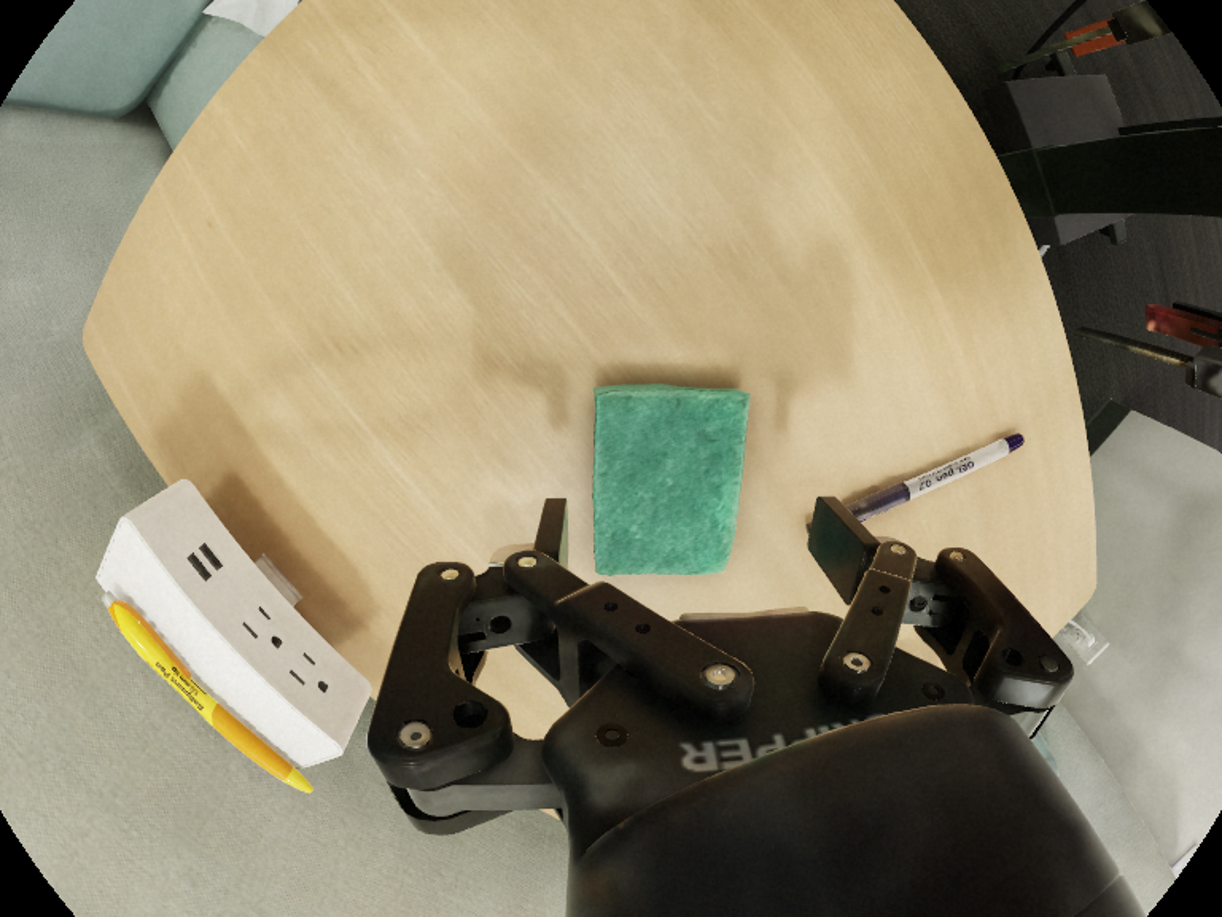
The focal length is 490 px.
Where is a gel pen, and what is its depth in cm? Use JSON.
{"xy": [912, 484], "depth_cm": 20.9}
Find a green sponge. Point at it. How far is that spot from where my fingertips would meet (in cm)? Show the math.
Where the fingertips would meet: pixel (688, 506), depth ≈ 17.4 cm
Green sponge: pixel (684, 444), depth ≈ 19.1 cm
Ahead = object depth - fingertip depth = 19.1 - 17.4 = 1.7 cm
Right of the fingertips ≈ 0.1 cm
Down from the fingertips ≈ -2.3 cm
Distance = √(ahead² + right² + down²) = √(1.7² + 0.1² + (-2.3)²) = 2.9 cm
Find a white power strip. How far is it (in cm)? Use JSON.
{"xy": [293, 714], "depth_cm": 15.6}
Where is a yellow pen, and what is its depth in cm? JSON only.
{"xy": [182, 682], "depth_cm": 14.1}
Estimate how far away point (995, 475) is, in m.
0.22
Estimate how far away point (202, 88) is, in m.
0.35
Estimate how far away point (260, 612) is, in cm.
16.7
